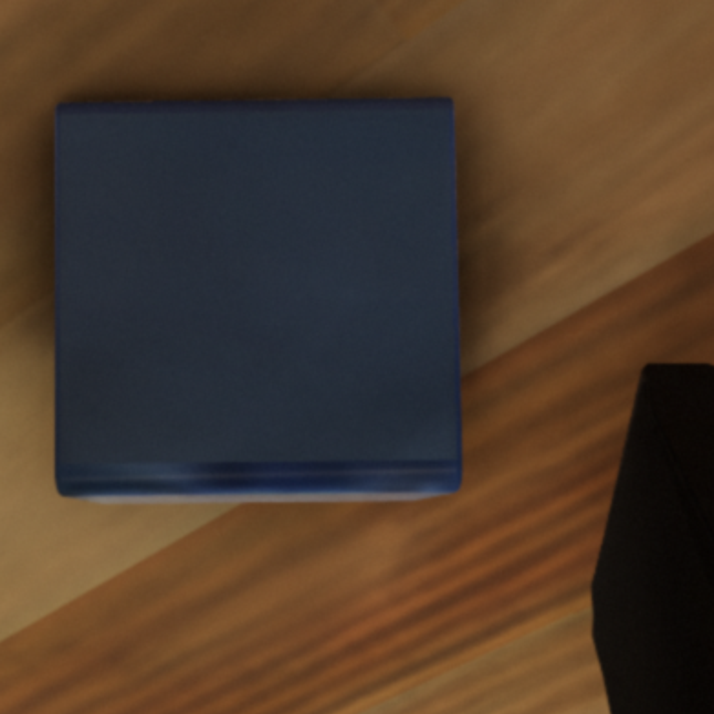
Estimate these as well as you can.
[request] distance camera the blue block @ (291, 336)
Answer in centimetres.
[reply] about 9.6 cm
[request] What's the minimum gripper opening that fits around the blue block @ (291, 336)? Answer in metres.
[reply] about 0.029 m
